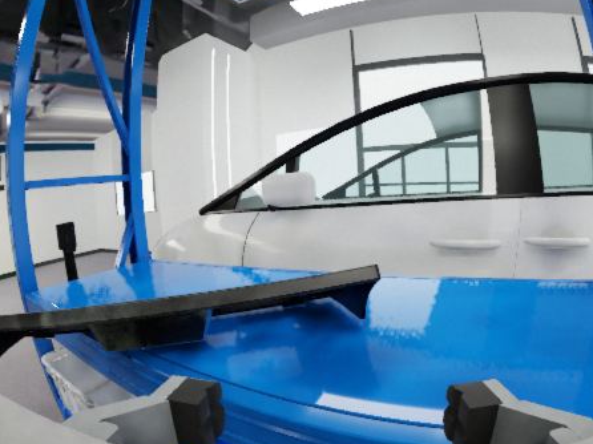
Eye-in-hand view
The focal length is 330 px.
How far to go forward till I'm level with the surface at (149, 322)?
A: 2.5 centimetres B: 9.9 centimetres C: 5.0 centimetres D: 19.5 centimetres
-> D: 19.5 centimetres
How far forward of the tool tip is the surface at (432, 302), along the tool axis?
A: 55.3 centimetres B: 34.3 centimetres
-> B: 34.3 centimetres
Sideways distance, fingertips to the surface at (432, 302)?
A: 13.3 centimetres right B: 13.3 centimetres left
-> A: 13.3 centimetres right
which way to nudge the arm for the surface at (149, 322), left or right
A: left B: right
-> A: left
